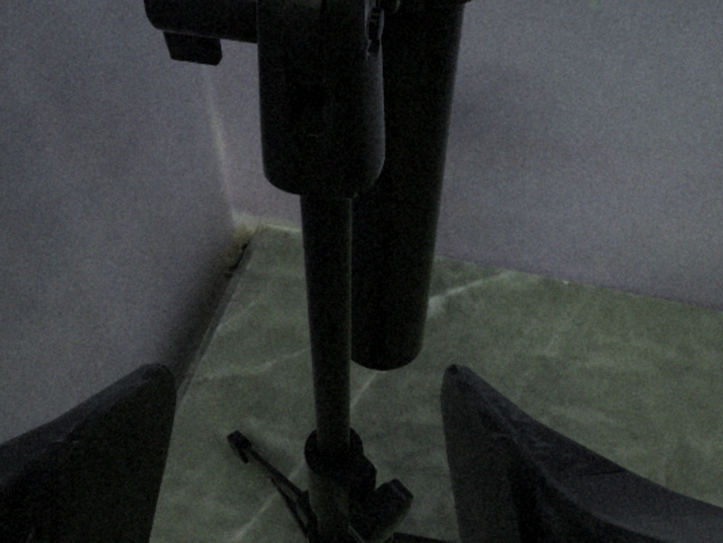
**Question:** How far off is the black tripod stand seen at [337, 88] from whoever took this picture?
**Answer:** Roughly 3.9 inches.

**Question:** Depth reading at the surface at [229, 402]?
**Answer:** Roughly 15.9 inches.

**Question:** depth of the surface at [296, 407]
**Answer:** Roughly 15.8 inches.

